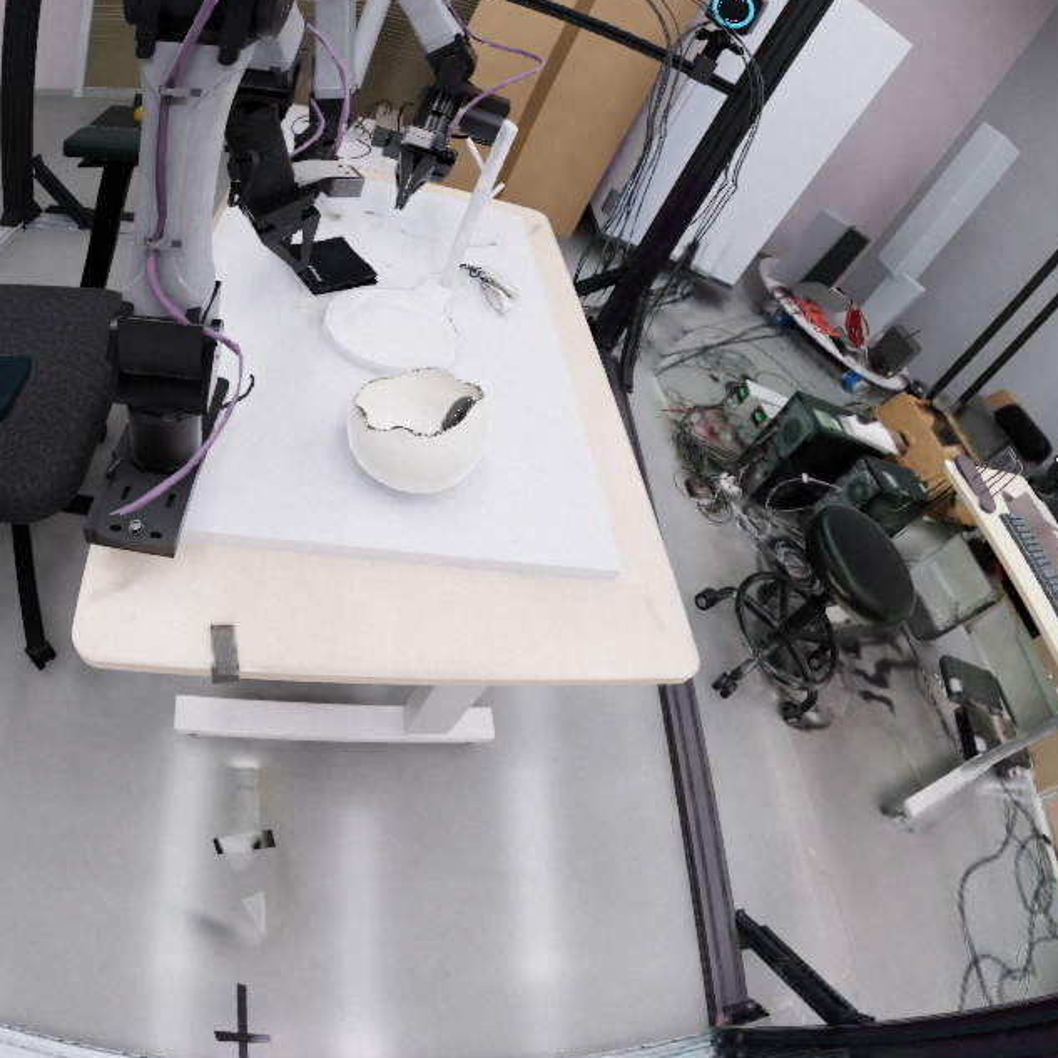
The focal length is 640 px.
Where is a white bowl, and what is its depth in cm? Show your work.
Location: (406, 417)
Edge pixels: (351, 448), (489, 414)
Size in the image = sqrt((489 - 351)^2 + (448 - 414)^2) = 142 px
Physical size: about 12.9 cm
Distance from the camera = focal length * physical size / size in the image = 640 * 12.9 / 142 = 58.1 cm
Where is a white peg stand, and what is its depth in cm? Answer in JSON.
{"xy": [385, 343], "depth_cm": 69.9}
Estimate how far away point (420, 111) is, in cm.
73.3
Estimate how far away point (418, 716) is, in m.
0.964
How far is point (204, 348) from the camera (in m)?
0.404
